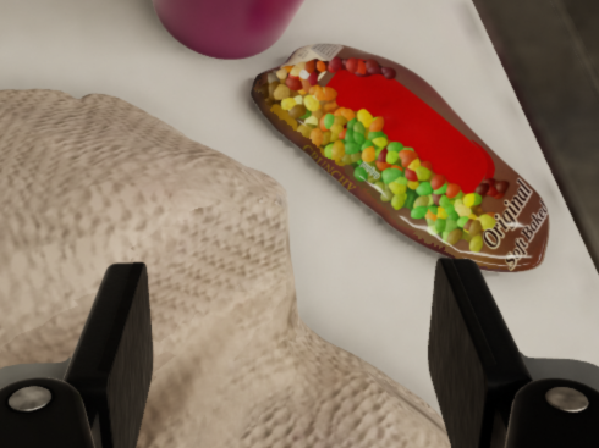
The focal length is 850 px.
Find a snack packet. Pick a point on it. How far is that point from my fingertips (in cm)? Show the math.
Where the fingertips would meet: pixel (290, 305), depth ≈ 14.8 cm
Snack packet: pixel (396, 133), depth ≈ 32.2 cm
Forward = object depth − fingertip depth = 32.2 − 14.8 = 17.4 cm
Right of the fingertips ≈ 4.4 cm
Down from the fingertips ≈ -5.8 cm
Distance = √(forward² + right² + down²) = √(17.4² + 4.4² + (-5.8)²) = 18.9 cm
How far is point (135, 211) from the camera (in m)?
0.227
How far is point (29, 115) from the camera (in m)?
0.276
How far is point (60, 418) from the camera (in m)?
0.097
